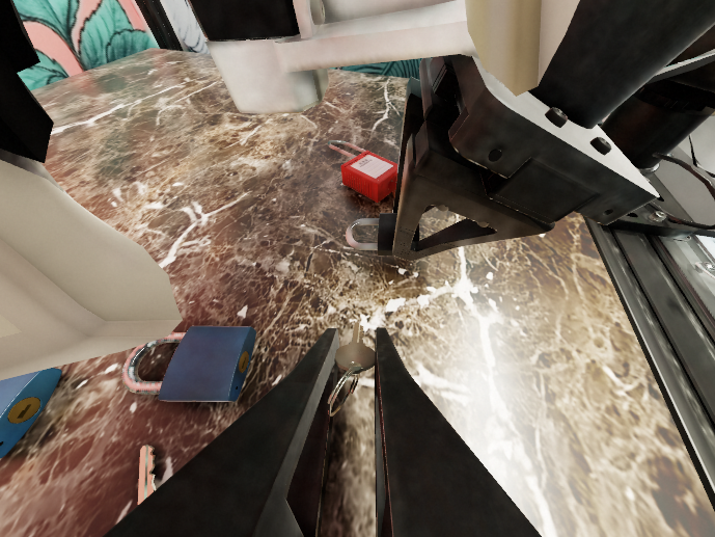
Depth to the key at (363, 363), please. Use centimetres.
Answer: 9 centimetres
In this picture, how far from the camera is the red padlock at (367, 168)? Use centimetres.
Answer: 21 centimetres
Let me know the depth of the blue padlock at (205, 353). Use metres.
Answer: 0.13 metres
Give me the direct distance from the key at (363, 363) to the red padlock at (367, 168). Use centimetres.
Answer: 18 centimetres
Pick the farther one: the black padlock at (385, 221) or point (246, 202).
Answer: point (246, 202)
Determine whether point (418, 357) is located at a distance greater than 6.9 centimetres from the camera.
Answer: yes
